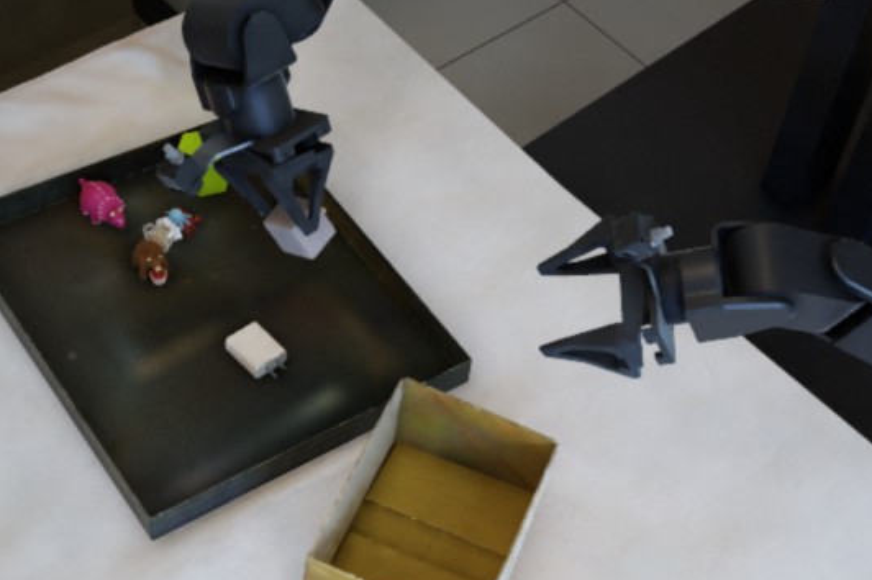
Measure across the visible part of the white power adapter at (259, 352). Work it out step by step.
Real size ≈ 4.9 cm
Edge pixels: (237, 331), (275, 368)
Size in pixels = √((275 - 237)² + (368 - 331)²) = 53 px
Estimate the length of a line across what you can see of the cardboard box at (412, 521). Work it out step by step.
Real size ≈ 15.0 cm
Edge pixels: (339, 491), (514, 563)
Size in pixels = √((514 - 339)² + (563 - 491)²) = 189 px
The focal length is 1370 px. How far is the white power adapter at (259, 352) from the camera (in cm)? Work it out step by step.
Distance from the camera = focal length × real size / size in pixels = 1370 × 4.9 / 53 = 126.7 cm
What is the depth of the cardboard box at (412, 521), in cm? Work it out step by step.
Distance from the camera = focal length × real size / size in pixels = 1370 × 15.0 / 189 = 108.7 cm
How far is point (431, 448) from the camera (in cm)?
120.2
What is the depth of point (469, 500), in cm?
118.9
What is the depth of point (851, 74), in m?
1.48
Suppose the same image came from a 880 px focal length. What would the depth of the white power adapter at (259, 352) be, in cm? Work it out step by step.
Distance from the camera = focal length × real size / size in pixels = 880 × 4.9 / 53 = 81.4 cm
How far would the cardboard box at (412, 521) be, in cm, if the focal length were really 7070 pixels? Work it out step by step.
Distance from the camera = focal length × real size / size in pixels = 7070 × 15.0 / 189 = 561.1 cm
